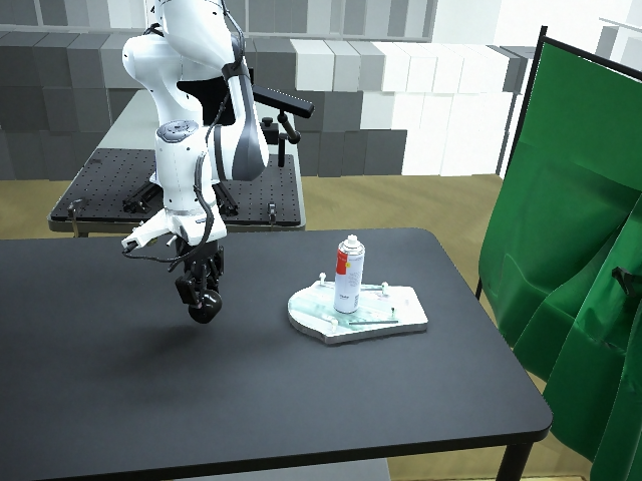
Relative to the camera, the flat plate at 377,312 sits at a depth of forty-five inches.
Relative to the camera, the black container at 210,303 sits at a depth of forty-one inches.
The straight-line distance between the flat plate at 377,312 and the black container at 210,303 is thirteen inches.
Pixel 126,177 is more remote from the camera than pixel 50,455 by thirty-one inches.
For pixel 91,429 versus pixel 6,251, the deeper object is pixel 6,251.
